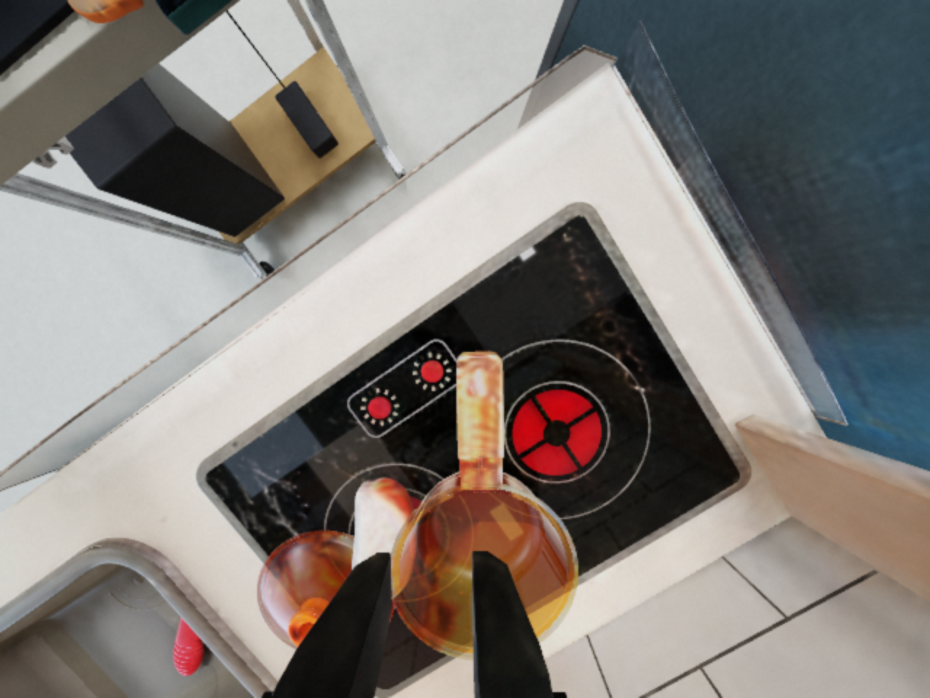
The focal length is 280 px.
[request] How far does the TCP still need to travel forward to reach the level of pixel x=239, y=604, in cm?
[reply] 6.9 cm along the approach axis.
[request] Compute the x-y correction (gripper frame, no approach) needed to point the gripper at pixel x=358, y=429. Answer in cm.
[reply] The gripper should go 5.0 cm to the left and 3.1 cm up.
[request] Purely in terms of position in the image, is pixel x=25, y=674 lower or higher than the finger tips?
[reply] In the image, pixel x=25, y=674 appears lower than the finger tips.
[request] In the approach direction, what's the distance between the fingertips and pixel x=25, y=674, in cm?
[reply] 11.0 cm or so.
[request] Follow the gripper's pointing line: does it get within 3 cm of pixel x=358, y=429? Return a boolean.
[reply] false
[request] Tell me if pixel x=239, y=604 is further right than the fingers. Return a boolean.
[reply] false
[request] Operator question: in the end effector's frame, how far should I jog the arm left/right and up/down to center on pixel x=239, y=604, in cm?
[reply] Aligning the claw with pixel x=239, y=604 in gripper coordinates takes 13.3 cm to the left and 8.7 cm down.
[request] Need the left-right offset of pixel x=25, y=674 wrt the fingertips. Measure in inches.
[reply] From here, 14.0 in to the left.
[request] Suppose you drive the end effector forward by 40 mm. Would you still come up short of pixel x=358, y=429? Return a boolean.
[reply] true
